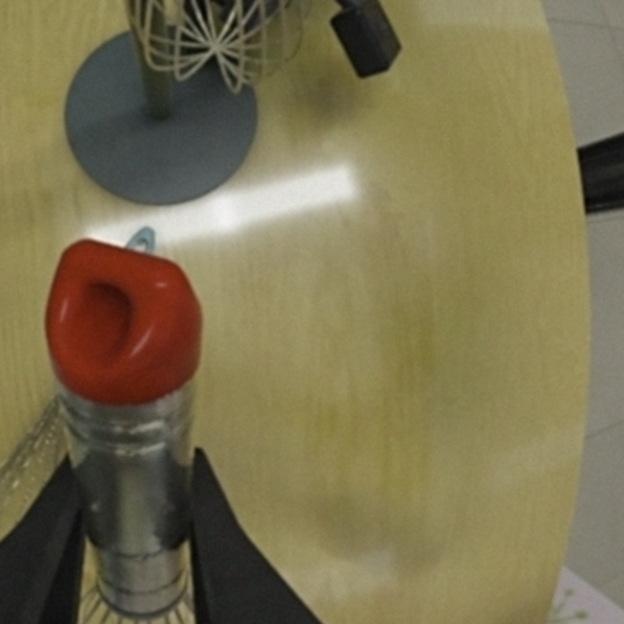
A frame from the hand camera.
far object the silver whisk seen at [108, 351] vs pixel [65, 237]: Pixel [65, 237]
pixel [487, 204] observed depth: 41.0cm
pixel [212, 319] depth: 35.8cm
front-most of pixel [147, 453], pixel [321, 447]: Pixel [147, 453]
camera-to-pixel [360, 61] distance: 27.8cm
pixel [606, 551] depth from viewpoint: 147.0cm
